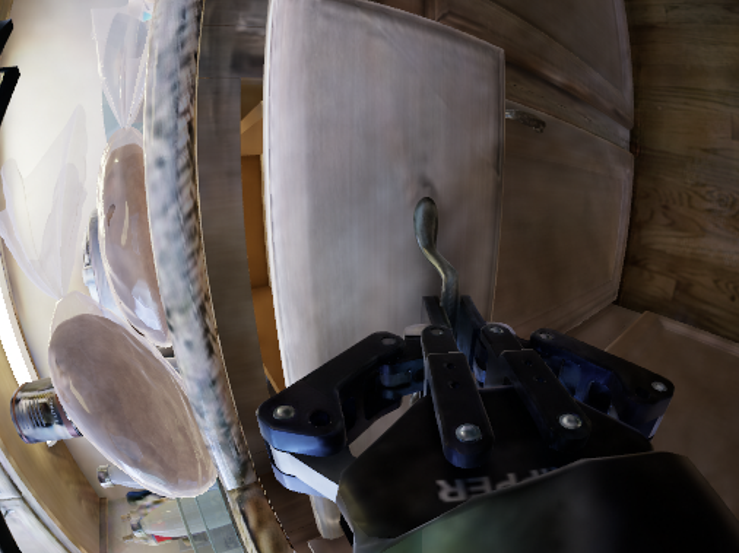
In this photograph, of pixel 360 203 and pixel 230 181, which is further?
pixel 230 181

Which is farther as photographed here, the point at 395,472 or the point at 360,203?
the point at 360,203

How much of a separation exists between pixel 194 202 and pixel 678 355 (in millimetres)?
659

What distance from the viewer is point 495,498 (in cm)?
3.6

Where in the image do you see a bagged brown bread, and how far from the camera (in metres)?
[110, 366], 0.218 metres

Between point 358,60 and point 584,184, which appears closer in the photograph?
point 358,60

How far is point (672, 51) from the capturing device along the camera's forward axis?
45.5 cm

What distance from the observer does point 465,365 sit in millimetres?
92

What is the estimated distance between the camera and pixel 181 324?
0.182 metres

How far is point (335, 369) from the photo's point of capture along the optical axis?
100 millimetres

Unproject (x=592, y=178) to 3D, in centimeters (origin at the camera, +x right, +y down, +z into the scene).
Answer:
(34.3, -15.6, 44.3)

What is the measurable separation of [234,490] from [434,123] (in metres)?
0.286

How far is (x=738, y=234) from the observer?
16.95 inches

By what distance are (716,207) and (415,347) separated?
0.837 m

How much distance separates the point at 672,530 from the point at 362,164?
0.142 metres

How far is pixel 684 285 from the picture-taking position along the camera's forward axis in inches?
22.34

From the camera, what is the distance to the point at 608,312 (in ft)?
1.987

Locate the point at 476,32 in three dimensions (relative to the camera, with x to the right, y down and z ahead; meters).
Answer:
(0.097, -0.232, 0.259)
